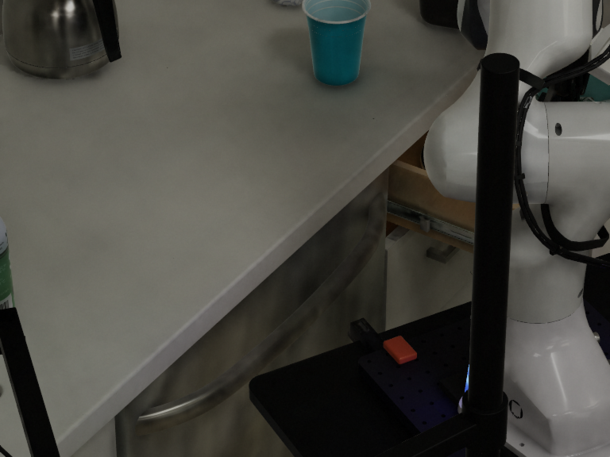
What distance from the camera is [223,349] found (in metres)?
2.84

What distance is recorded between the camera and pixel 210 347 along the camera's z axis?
110.37 inches

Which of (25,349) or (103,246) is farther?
(103,246)

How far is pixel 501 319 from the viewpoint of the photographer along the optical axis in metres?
2.06

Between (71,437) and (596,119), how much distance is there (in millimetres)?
707

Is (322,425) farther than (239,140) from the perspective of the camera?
No

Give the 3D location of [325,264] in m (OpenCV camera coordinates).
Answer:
(0.027, 0.048, 3.006)

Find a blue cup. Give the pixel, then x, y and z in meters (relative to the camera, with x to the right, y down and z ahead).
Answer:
[343,35], at (0.053, -0.266, 3.084)

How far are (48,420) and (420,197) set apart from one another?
1.16 meters

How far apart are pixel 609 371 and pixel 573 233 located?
19.8cm

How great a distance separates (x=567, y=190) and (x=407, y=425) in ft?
1.24

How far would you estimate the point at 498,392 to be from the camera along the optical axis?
83.09 inches

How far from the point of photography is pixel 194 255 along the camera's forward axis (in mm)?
2838

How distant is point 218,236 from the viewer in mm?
2868

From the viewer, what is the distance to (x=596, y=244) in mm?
2462

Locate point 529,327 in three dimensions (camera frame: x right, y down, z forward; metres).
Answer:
(0.250, 0.110, 2.501)

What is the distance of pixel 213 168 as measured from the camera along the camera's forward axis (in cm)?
298.9
